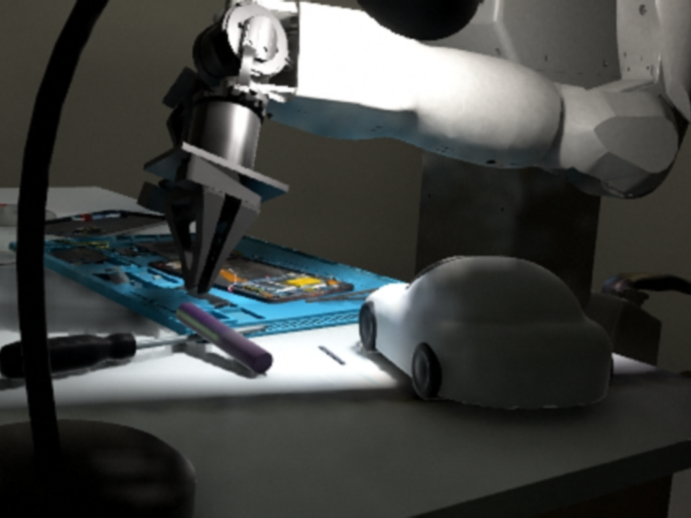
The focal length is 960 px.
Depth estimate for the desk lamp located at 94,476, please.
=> 16.9 inches
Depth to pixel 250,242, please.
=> 47.5 inches
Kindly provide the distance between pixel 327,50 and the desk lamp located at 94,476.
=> 19.5 inches
